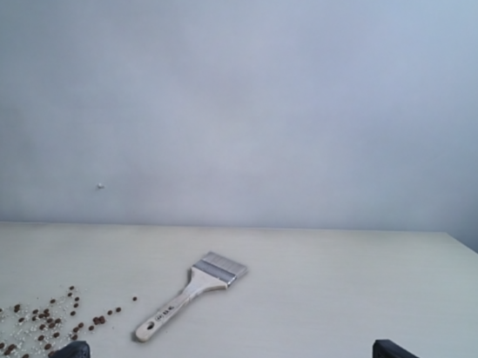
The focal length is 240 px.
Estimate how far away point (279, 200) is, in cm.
61.9
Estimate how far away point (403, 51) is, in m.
0.48
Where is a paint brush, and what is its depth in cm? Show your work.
Location: (204, 271)
Edges: (136, 340), (231, 258)
Span in pixels = sqrt((231 - 136)**2 + (340 - 258)**2) = 125 px
True span ~ 22.9 cm
Distance from the camera = focal length * true span / span in pixels = 240 * 22.9 / 125 = 44.0 cm
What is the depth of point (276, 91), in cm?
53.9
